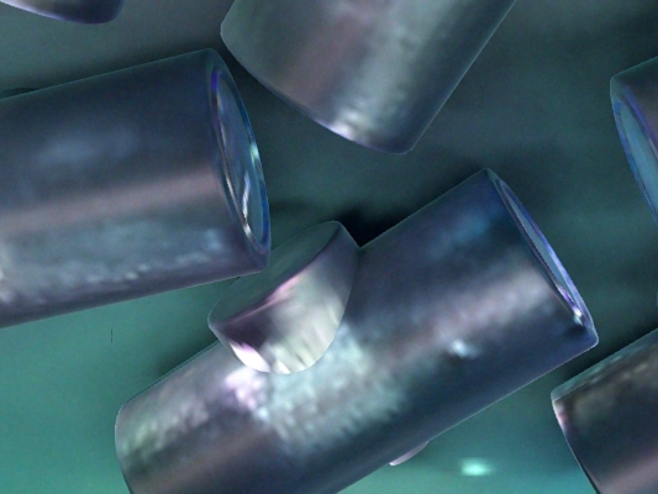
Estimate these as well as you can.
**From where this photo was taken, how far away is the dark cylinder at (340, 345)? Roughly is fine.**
21 centimetres

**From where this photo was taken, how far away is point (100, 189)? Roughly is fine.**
18 centimetres

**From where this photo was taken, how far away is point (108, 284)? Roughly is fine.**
19 centimetres

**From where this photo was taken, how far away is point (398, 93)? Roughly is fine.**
18 centimetres

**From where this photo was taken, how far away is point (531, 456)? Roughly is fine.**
27 centimetres

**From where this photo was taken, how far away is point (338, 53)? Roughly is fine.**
17 centimetres

